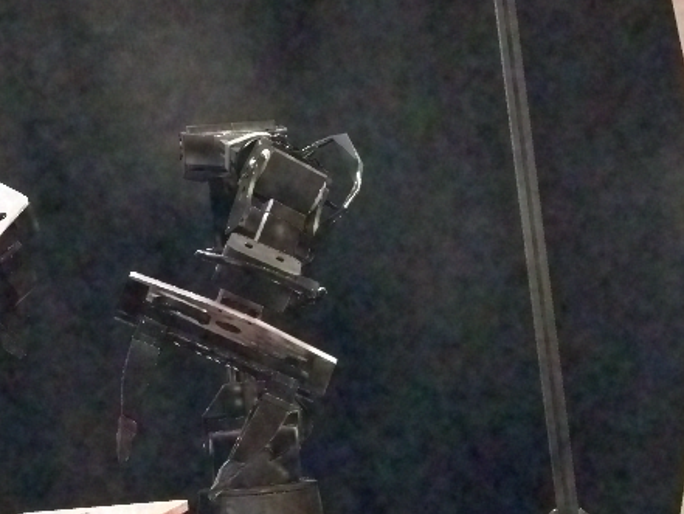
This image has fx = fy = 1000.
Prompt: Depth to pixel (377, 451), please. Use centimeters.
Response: around 118.3 cm

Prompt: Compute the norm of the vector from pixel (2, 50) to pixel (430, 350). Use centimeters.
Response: around 65.0 cm

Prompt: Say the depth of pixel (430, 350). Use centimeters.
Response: around 115.5 cm

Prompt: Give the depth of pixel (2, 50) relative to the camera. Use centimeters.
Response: around 125.2 cm

